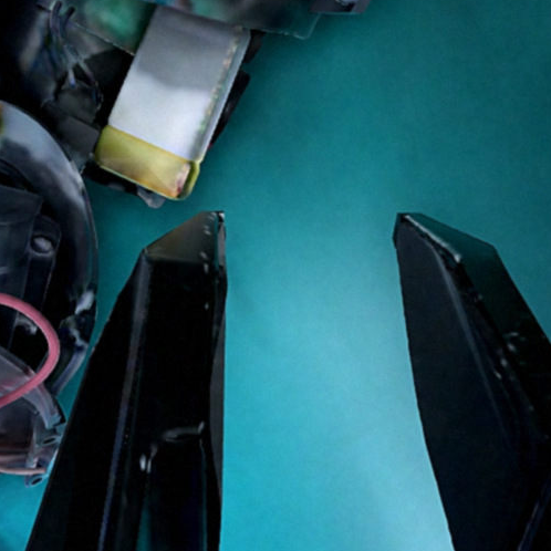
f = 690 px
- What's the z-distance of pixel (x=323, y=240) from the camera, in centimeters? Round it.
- The camera is 15 cm from pixel (x=323, y=240).
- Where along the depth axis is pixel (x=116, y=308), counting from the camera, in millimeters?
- Looks like 76 mm.
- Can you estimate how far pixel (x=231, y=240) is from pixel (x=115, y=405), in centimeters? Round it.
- approx 9 cm
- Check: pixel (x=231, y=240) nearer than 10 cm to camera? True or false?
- false
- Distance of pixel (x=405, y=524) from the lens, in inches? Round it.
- Around 7 in.
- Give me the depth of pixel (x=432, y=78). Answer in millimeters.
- Its depth is about 146 mm.
